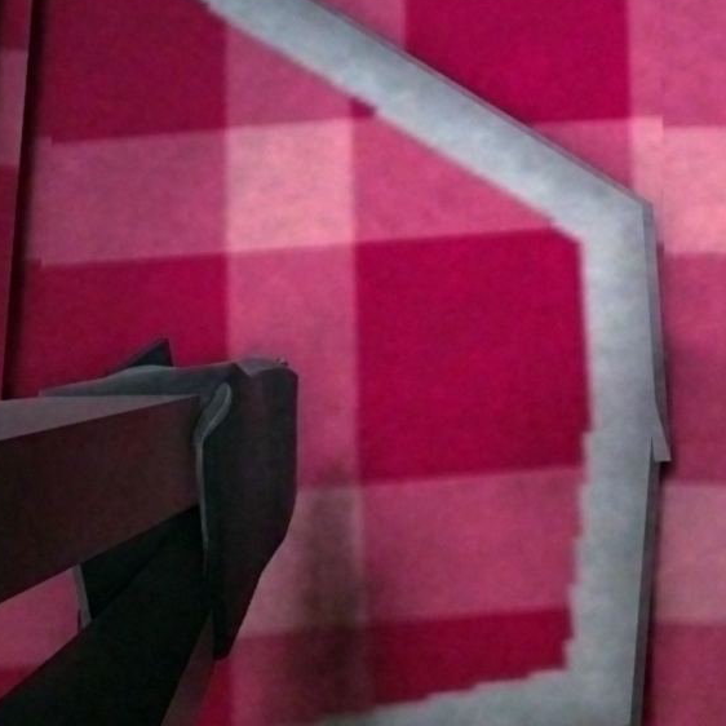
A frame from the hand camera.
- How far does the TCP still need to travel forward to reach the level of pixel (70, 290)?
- 2.2 centimeters
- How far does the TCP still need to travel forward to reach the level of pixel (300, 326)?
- 1.7 centimeters
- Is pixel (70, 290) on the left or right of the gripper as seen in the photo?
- left
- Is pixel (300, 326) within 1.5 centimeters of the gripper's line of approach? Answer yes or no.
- no
